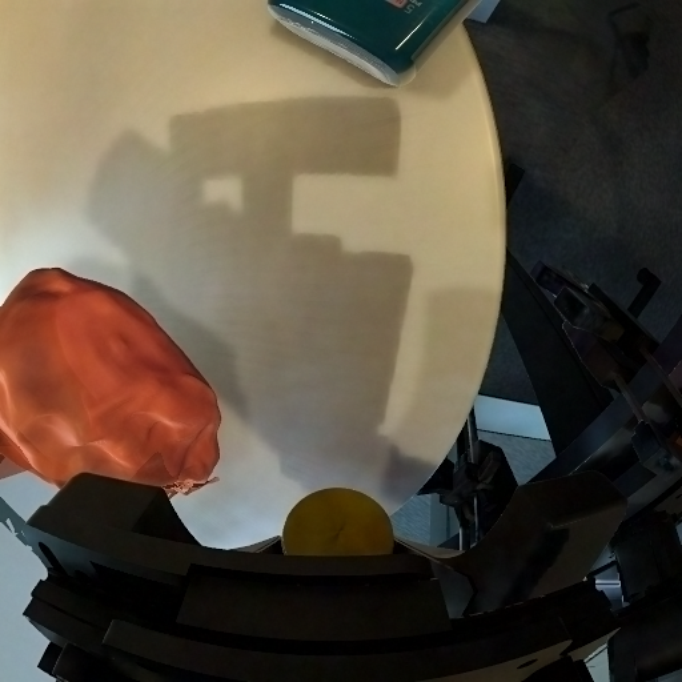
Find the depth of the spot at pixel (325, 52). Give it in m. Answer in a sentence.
Its depth is about 0.101 m.
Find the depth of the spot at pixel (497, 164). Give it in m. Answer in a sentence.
Its depth is about 0.114 m.
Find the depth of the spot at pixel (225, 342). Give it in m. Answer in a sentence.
Its depth is about 0.194 m.
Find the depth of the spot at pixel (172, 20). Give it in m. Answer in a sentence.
Its depth is about 0.095 m.
